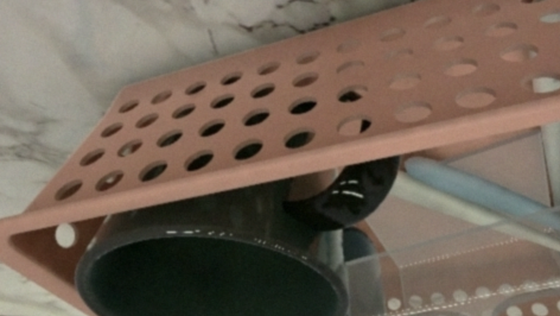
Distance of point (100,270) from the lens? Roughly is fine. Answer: 0.14 m
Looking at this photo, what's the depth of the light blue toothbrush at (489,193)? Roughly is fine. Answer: 0.18 m
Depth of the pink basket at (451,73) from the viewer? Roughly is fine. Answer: 0.16 m
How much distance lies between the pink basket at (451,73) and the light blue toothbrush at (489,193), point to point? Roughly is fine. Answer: 0.07 m
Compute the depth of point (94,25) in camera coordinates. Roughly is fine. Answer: 0.17 m
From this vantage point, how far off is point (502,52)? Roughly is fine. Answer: 0.10 m
